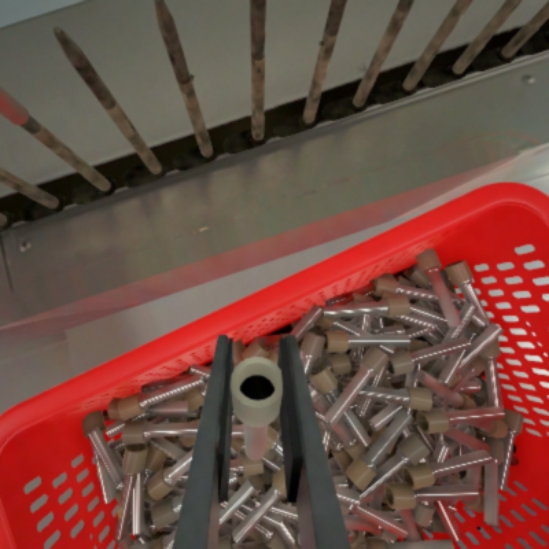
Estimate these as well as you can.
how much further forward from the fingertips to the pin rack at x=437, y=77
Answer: 25.2 cm
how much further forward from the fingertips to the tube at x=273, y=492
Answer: 5.1 cm
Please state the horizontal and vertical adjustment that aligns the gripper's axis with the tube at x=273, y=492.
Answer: 2.0 cm to the right, 23.1 cm down
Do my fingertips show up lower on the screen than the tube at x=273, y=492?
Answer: no
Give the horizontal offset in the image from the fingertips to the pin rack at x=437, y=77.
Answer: 17.8 cm to the right
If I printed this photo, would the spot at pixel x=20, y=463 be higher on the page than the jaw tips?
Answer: no
